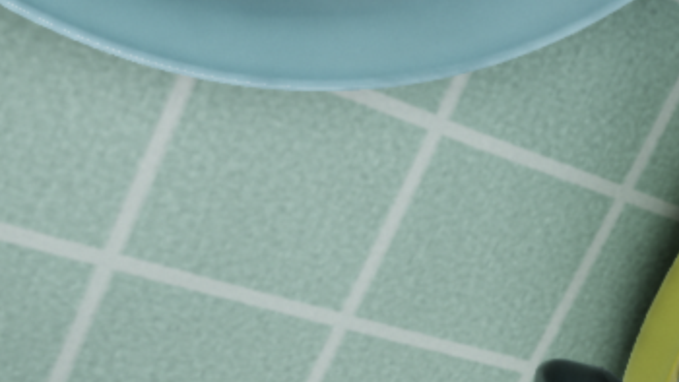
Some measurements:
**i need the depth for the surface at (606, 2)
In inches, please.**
5.7 in

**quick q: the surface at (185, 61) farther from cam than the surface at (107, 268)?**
no

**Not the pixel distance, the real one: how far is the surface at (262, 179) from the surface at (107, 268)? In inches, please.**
1.2 in

